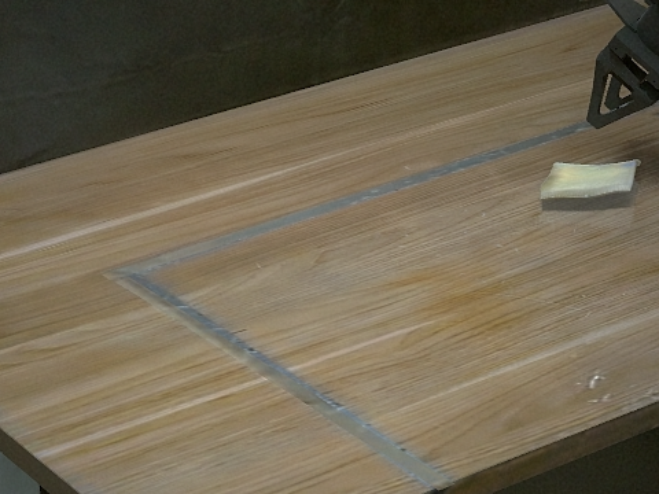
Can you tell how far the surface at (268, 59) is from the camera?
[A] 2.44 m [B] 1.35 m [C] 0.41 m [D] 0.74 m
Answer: A
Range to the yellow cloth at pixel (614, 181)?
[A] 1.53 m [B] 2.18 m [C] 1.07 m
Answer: B
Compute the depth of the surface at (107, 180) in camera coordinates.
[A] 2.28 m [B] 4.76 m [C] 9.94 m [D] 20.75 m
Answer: A
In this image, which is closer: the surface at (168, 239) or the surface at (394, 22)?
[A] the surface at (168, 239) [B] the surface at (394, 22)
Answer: A
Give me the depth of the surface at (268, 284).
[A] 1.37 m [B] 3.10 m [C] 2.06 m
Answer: C
